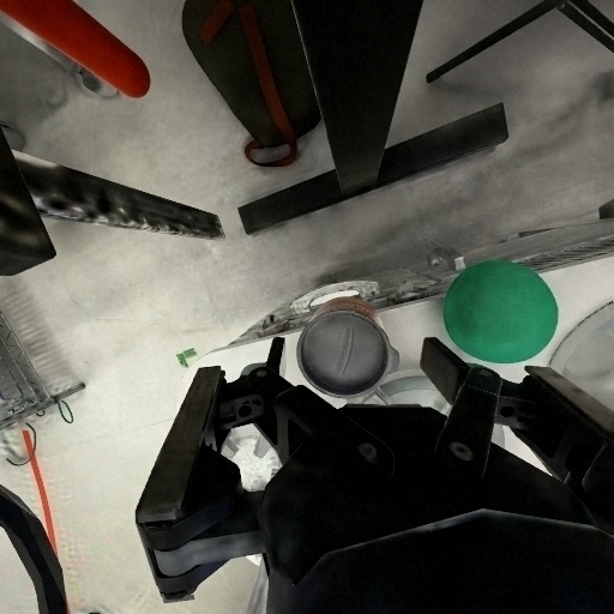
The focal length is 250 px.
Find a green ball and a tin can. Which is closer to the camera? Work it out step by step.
Green ball: pixel (482, 305), depth ≈ 15.4 cm
Tin can: pixel (345, 306), depth ≈ 17.7 cm
Compare the depths: 15.4 < 17.7
Closer: green ball
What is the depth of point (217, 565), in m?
0.066
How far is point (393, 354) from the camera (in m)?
0.165
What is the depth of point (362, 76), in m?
0.207
